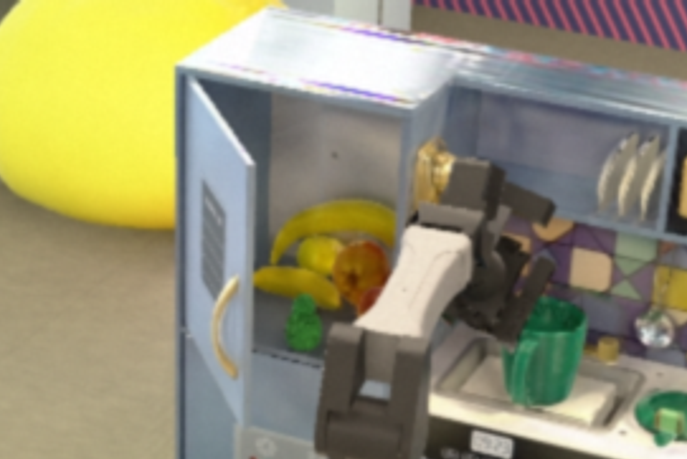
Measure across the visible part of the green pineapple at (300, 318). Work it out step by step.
Actual size ≈ 6.0 cm
Opposite edges: (295, 299), (308, 349)
Size in the image = sqrt((308 - 295)^2 + (349 - 299)^2) = 52 px
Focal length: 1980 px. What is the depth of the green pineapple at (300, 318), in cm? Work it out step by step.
Depth = focal length * actual size / size in the image = 1980 * 6.0 / 52 = 228.5 cm
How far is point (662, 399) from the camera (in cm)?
227.0
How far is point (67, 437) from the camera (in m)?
3.92
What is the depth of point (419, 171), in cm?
214.4
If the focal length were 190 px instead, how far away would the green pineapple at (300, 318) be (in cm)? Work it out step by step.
Depth = focal length * actual size / size in the image = 190 * 6.0 / 52 = 21.9 cm
